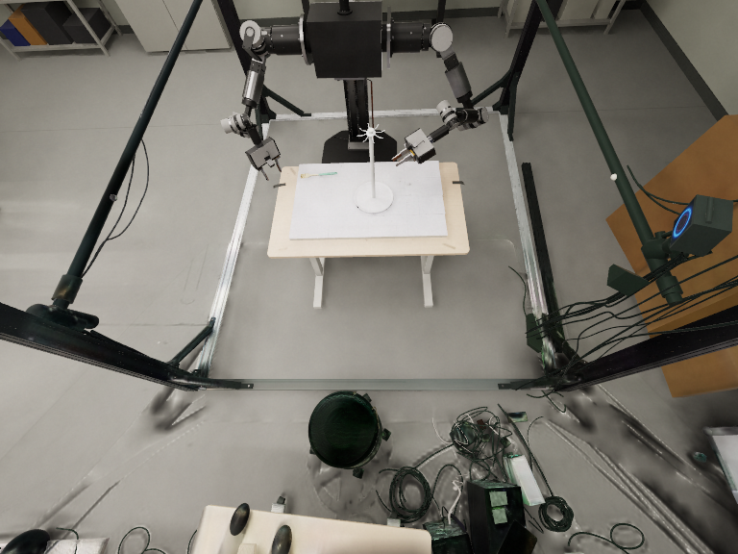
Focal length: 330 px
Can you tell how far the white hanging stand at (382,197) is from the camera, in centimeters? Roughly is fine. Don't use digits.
One hundred seventy-three centimetres.
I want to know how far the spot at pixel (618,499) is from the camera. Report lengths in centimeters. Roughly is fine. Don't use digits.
One hundred sixty-three centimetres.
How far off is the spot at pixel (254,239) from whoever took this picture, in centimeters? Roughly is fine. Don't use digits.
Two hundred forty-two centimetres.
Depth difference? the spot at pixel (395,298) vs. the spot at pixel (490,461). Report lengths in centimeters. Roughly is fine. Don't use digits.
Forty-four centimetres.
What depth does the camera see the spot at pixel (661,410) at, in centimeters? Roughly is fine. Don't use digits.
One hundred eighty centimetres.
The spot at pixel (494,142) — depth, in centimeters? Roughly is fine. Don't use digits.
Two hundred seventy-five centimetres.
